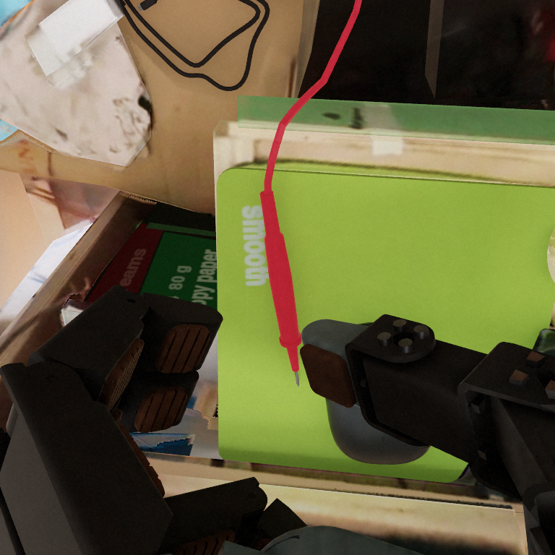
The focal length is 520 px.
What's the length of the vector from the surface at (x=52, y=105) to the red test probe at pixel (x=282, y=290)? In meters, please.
0.32m
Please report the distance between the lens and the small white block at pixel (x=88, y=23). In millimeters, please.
375mm
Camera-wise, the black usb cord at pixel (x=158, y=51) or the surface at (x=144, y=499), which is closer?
The surface at (x=144, y=499)
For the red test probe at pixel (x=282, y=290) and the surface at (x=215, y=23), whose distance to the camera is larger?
The surface at (x=215, y=23)
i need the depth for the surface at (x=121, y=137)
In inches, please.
19in
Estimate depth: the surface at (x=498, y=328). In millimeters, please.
258mm
